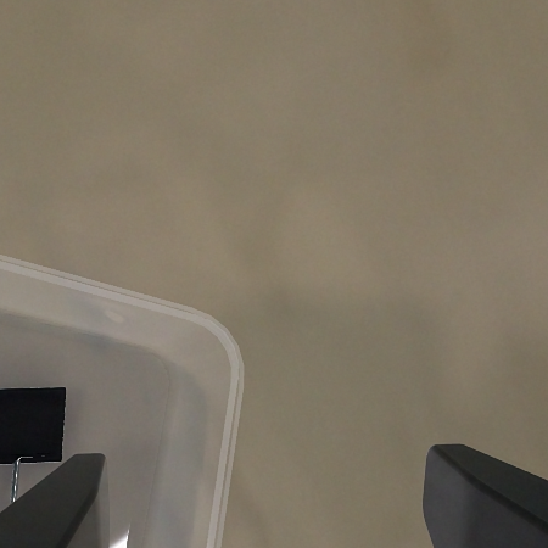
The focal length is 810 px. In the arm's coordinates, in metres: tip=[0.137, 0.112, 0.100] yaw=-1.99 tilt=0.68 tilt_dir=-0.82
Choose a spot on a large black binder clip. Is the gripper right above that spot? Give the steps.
Large black binder clip: at (23, 434)
Where the gripper would land: (87, 528)
Offset right in the picture: about -0.018 m
Offset up in the picture: about 0.023 m
Picture right, in the arm's axes = (cos(yaw), sin(yaw)) = (cos(-1.99), sin(-1.99)) = (-0.407, -0.913)
Picture up, in the arm's axes = (-sin(yaw), cos(yaw)) = (0.913, -0.407)
Move = offset right * picture right + offset up * picture up = -0.018 * (-0.407, -0.913) + 0.023 * (0.913, -0.407) = (0.028, 0.007) m
Goal = tip + move = (0.137, 0.112) + (0.028, 0.007) = (0.165, 0.119) m
Length of the move = sqrt(0.028^2 + 0.007^2) = 0.029 m
Lined up (within 0.02 m)? 0.029 >= 0.02, so no
